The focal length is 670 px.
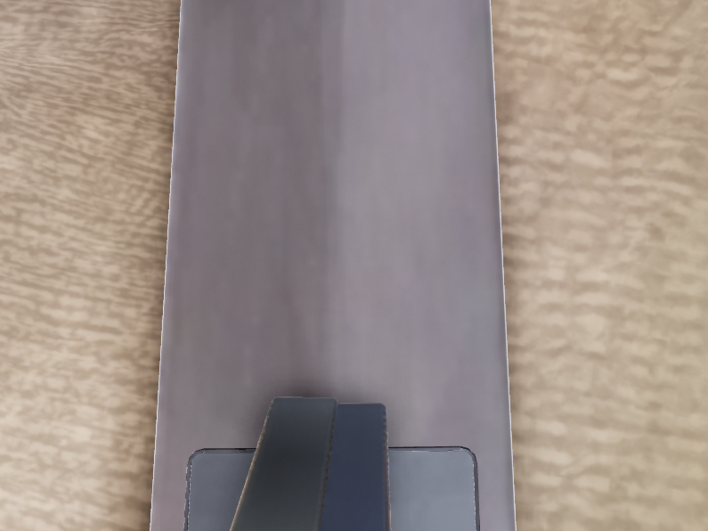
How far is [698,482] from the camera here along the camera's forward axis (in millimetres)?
101

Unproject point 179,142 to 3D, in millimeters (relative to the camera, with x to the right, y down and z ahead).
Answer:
(-25, -18, 98)

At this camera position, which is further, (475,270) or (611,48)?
(611,48)

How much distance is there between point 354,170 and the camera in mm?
93

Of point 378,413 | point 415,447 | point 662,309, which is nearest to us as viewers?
point 378,413

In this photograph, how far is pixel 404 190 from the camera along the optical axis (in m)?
0.093

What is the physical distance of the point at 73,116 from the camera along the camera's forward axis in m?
0.118

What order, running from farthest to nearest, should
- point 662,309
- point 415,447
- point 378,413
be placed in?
point 662,309 → point 415,447 → point 378,413

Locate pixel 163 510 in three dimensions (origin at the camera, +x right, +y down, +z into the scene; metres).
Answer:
(-0.024, 0.031, 0.087)

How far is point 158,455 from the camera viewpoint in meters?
0.089

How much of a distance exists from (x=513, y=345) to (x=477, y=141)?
0.033 m

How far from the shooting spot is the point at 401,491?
0.085 m

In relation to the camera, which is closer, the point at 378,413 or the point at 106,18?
the point at 378,413

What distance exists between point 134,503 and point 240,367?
0.105ft

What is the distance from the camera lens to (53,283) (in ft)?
0.364

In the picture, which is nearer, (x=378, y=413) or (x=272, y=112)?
(x=378, y=413)

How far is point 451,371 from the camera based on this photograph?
8.9 centimetres

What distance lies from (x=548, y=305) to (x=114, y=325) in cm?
7.0

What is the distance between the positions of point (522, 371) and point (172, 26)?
0.087m

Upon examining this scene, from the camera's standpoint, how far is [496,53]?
0.119 meters

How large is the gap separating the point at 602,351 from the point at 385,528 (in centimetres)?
6.8

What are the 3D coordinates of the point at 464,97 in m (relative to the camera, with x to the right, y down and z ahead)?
(0.016, -0.024, 0.096)
